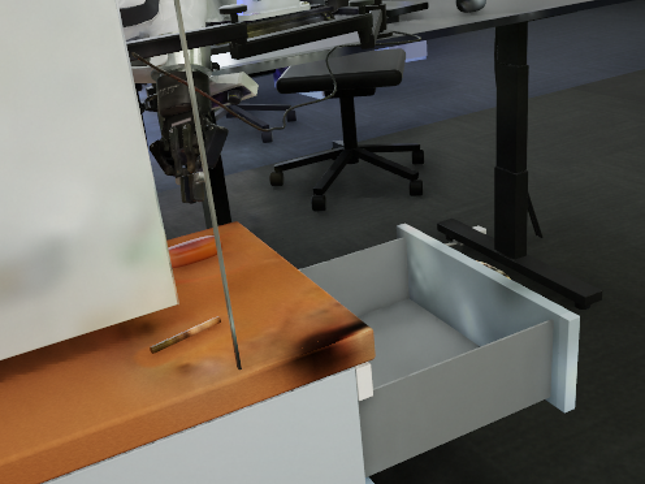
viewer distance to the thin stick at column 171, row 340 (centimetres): 78
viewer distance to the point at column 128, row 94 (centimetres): 68
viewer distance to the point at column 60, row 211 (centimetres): 69
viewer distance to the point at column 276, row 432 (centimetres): 76
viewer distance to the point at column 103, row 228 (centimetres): 71
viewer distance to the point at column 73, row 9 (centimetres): 64
